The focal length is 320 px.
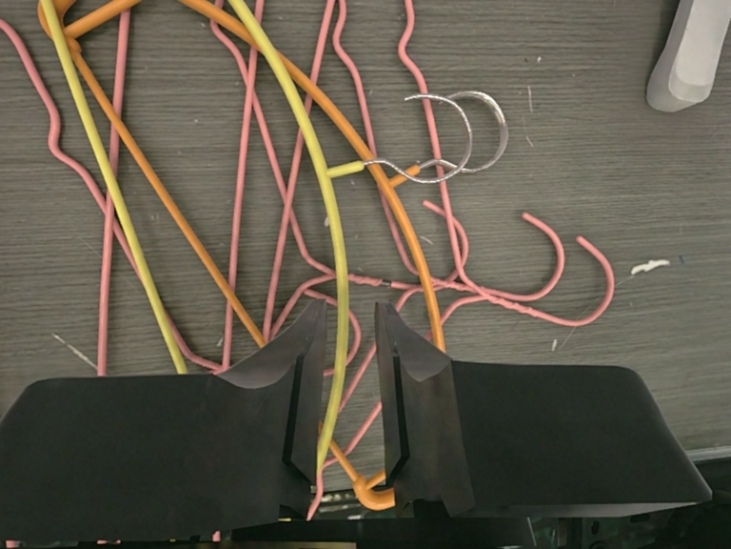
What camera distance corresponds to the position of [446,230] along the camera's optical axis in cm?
21.6

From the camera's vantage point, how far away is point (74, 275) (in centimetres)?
19.3

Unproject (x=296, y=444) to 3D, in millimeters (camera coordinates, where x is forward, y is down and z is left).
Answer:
(73, 39, 16)

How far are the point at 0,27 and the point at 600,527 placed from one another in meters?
0.47

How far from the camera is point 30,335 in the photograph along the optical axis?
0.19 metres

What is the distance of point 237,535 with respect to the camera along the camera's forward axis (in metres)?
0.07

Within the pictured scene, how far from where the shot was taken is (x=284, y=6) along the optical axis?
0.19 meters

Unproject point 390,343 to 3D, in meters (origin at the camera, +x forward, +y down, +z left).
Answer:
(0.095, 0.020, -0.007)

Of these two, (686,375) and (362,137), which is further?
(686,375)

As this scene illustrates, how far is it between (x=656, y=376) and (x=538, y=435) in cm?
30.8

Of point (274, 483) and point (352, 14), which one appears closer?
point (274, 483)

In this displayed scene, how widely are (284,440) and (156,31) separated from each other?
23.0cm

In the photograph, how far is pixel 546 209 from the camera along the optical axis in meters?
0.22

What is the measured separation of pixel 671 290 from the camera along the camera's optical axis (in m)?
0.24

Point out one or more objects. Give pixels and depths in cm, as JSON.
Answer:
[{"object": "orange hanger", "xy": [72, 30], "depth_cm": 16.8}, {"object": "yellow hanger", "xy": [311, 143], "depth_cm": 16.9}, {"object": "thin pink wire hanger", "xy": [102, 335], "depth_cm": 18.8}]

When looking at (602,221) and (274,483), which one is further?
(602,221)

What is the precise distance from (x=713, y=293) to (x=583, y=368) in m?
0.32

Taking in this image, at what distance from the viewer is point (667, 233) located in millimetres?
235
